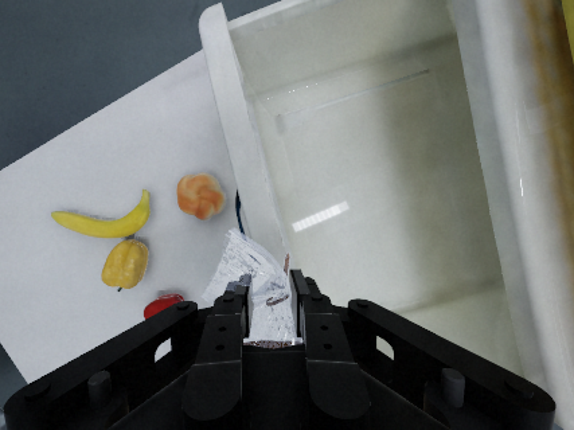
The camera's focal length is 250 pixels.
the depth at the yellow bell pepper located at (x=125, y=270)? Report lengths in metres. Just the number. 0.441
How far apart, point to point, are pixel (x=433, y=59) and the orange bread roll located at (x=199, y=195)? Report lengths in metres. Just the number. 0.411
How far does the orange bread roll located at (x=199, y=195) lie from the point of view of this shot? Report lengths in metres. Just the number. 0.463
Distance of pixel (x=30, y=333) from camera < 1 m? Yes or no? Yes.
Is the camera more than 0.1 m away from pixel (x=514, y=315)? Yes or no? Yes.
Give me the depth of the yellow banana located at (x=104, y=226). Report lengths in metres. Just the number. 0.451
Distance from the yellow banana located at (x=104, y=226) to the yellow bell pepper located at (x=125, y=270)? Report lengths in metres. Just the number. 0.098
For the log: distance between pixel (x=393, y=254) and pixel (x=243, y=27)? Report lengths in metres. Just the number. 0.324
